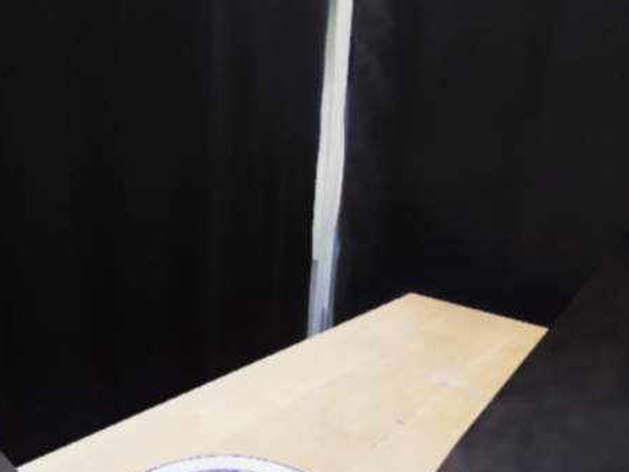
The surface at (436, 400) is at a depth of 16 inches.
Looking through the camera, the surface at (593, 149) is about 22 inches away.
Taking depth into account, the surface at (190, 14) and the surface at (99, 304) are 16 inches apart.
